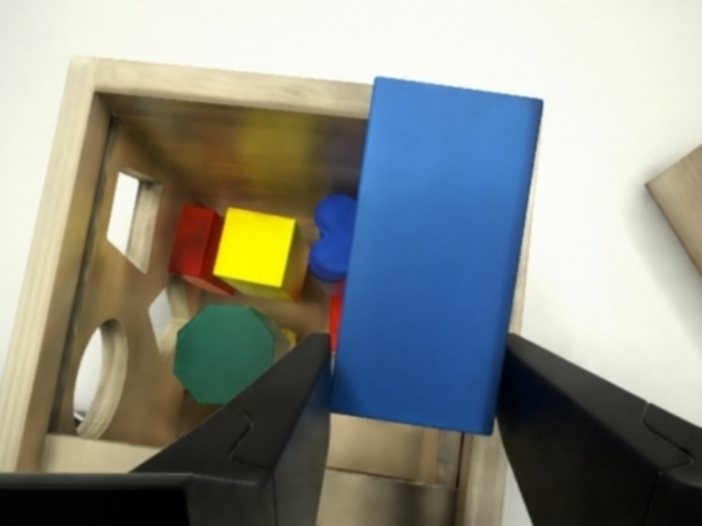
<question>Tell me whether the blue block near column 398, row 296 is closer to the camera than the point at column 612, row 111.
[A] Yes
[B] No</question>
<answer>[A] Yes</answer>
<question>Report the depth value at the point at column 286, row 120.
[A] 0.803 m
[B] 0.368 m
[C] 1.755 m
[D] 0.168 m</question>
<answer>[D] 0.168 m</answer>
<question>Find which of the point at column 565, row 460 and the point at column 410, row 485 lies farther from the camera.
[A] the point at column 410, row 485
[B] the point at column 565, row 460</question>
<answer>[A] the point at column 410, row 485</answer>
<question>Guess how far the point at column 616, row 7 is from the lens.
[A] 0.322 m
[B] 0.187 m
[C] 0.556 m
[D] 0.108 m</question>
<answer>[A] 0.322 m</answer>
